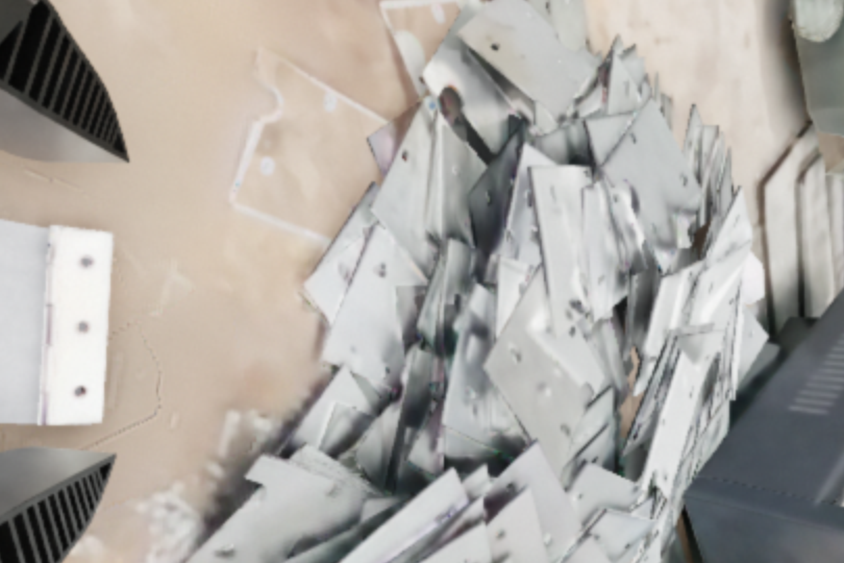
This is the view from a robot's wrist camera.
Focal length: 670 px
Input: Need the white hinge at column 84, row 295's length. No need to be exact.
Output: 6cm.
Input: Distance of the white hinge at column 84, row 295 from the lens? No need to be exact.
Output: Estimated at 20cm.
